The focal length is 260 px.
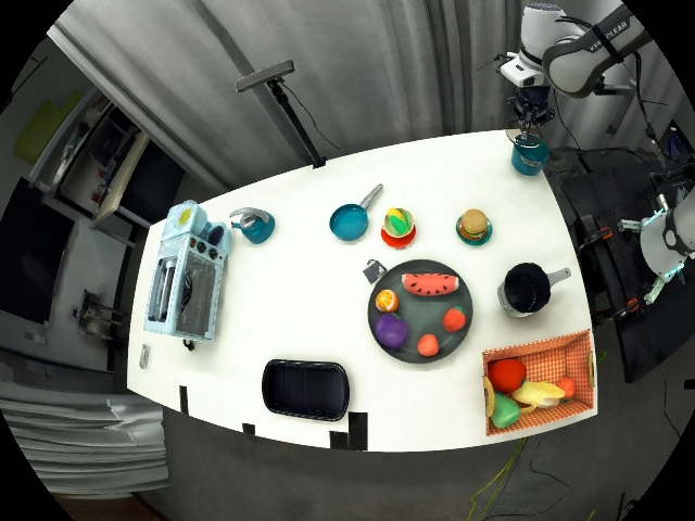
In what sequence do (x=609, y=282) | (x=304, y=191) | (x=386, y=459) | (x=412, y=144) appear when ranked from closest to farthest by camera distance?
1. (x=609, y=282)
2. (x=412, y=144)
3. (x=304, y=191)
4. (x=386, y=459)

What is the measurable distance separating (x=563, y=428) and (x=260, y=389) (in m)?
1.496

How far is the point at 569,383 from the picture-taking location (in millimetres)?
376

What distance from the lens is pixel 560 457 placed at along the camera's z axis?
76.3cm

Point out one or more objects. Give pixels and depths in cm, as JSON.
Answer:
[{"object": "black baking tray", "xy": [300, 382], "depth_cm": 63.6}, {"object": "light blue toaster oven", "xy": [197, 244], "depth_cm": 72.2}, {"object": "red toy tomato", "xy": [502, 371], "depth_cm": 43.0}, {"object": "red strawberry", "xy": [458, 314], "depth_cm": 52.6}]

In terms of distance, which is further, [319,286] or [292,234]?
[292,234]

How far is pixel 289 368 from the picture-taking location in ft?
2.165

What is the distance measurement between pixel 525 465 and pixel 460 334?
1.162 m

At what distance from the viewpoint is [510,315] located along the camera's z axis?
530mm

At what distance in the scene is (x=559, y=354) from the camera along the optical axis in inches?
17.51

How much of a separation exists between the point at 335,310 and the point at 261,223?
37.3cm

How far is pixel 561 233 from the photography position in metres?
0.540

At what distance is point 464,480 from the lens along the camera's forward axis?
916 mm

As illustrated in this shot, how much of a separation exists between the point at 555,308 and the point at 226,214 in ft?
3.786

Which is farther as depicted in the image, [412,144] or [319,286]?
[412,144]

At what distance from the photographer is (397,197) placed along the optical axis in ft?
2.428

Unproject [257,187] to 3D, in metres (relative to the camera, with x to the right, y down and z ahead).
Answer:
(-0.354, -0.289, 0.959)

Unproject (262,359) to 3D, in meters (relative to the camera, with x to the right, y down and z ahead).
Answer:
(-0.250, 0.291, 0.697)
